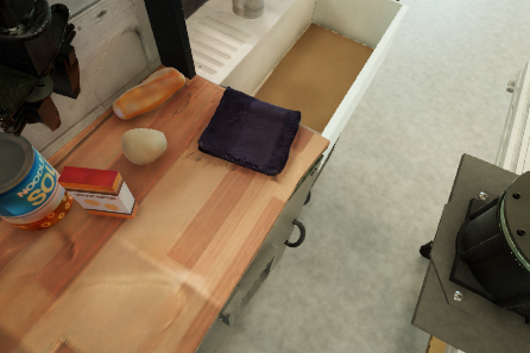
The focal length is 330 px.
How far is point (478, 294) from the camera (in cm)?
27.2
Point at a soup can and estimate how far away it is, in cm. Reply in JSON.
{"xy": [5, 178], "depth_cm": 27.2}
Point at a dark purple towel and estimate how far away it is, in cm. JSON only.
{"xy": [259, 128], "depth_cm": 40.7}
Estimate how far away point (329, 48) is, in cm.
64.4
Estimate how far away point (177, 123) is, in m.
0.41
